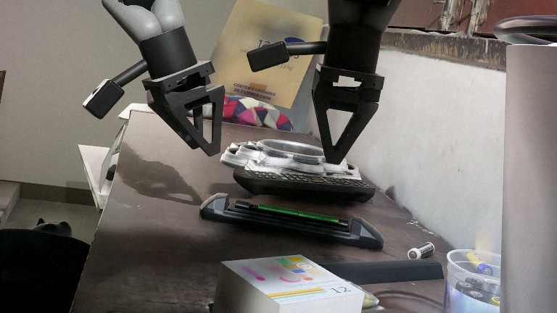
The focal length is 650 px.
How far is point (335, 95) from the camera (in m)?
0.66
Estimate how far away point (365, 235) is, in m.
0.75
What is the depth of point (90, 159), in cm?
220.8
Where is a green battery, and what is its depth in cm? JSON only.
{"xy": [268, 206], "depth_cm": 77.2}
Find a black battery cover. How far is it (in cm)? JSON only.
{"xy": [418, 270], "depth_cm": 68.4}
